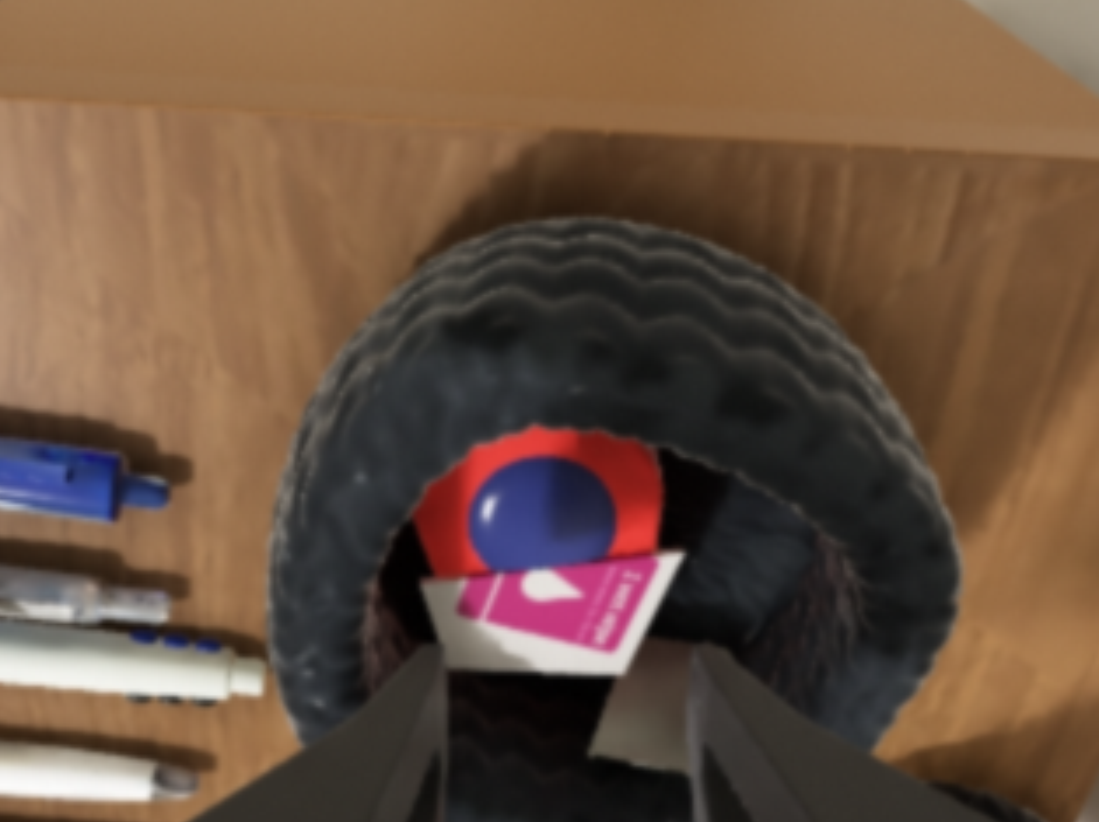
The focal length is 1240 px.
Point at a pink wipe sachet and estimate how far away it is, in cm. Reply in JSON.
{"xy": [600, 627], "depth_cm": 20.5}
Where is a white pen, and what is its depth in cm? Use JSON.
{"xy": [19, 774], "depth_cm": 24.8}
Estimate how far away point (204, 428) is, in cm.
21.3
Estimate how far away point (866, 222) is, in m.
0.19
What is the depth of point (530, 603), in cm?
20.2
